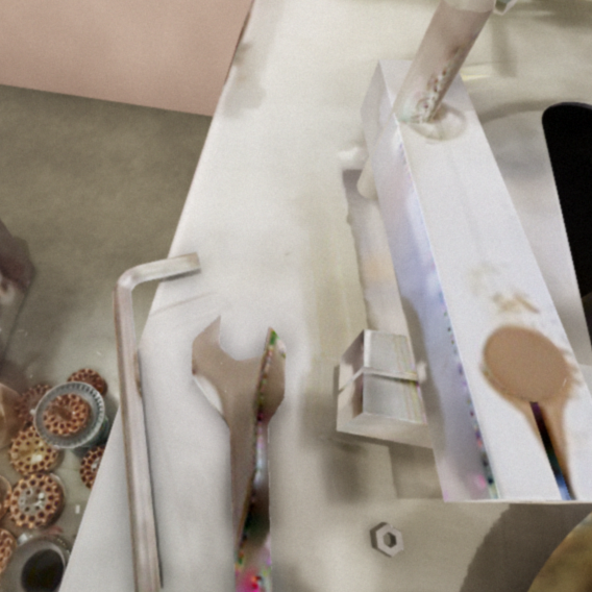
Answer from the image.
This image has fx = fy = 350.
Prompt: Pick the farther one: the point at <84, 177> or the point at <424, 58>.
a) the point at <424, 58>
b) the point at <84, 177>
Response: b

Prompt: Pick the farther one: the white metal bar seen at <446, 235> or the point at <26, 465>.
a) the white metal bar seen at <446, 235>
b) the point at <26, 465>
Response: b

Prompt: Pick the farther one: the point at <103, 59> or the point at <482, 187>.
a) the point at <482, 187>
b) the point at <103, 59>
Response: b

